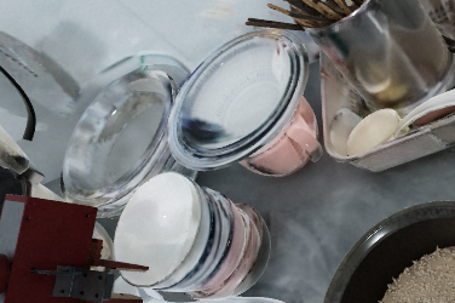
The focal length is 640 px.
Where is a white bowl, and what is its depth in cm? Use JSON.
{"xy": [179, 218], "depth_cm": 75.6}
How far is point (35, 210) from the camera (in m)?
0.572
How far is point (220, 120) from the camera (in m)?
0.836
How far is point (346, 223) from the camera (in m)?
0.744
